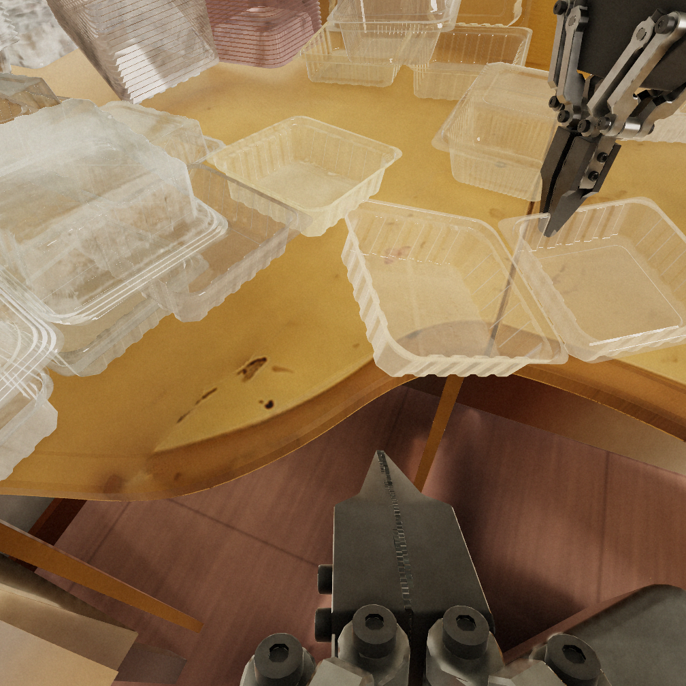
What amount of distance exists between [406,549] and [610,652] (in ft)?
2.238

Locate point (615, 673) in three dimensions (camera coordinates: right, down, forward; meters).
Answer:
(0.331, 0.402, 0.561)

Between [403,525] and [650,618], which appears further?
[650,618]

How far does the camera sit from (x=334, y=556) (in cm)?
8.1

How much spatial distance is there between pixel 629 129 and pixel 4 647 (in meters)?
0.400

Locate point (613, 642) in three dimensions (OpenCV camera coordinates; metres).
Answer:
(0.340, 0.376, 0.580)

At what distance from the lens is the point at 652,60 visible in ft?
0.658

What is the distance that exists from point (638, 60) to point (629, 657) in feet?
2.196

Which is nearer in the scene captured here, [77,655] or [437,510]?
[437,510]

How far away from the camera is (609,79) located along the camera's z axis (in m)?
0.220

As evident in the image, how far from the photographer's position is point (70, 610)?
39.5 cm

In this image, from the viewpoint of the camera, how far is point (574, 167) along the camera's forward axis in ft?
0.833

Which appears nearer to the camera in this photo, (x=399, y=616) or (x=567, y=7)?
(x=399, y=616)

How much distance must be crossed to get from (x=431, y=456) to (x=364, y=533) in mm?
566

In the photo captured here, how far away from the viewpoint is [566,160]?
0.260 metres

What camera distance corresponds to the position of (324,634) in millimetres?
77

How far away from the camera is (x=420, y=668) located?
74 mm
